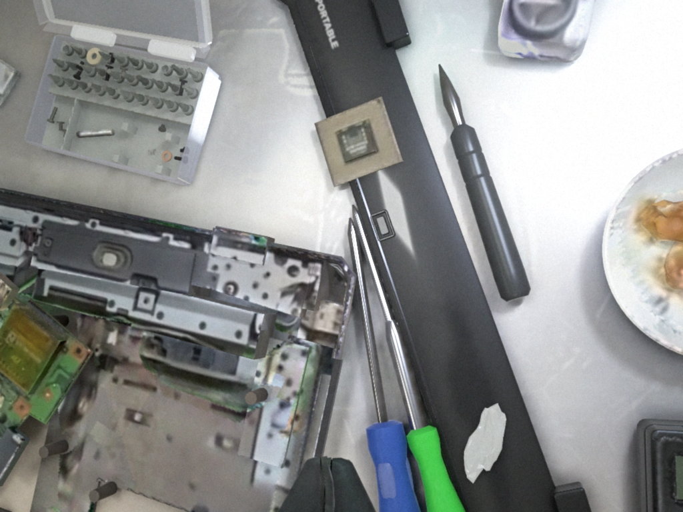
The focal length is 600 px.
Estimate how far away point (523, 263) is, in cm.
27.6
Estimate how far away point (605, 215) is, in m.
0.269
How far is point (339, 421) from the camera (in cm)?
29.0
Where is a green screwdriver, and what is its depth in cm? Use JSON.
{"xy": [424, 444], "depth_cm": 26.5}
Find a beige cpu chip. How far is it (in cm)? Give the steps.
Pixel: (362, 155)
Edge pixels: (323, 154), (392, 129)
Apparent size = √((392 − 323)² + (154 − 129)²) = 73 px
Actual size ≈ 3.5 cm
Distance = focal length × actual size ÷ apparent size = 600 × 3.5 ÷ 73 = 28.8 cm
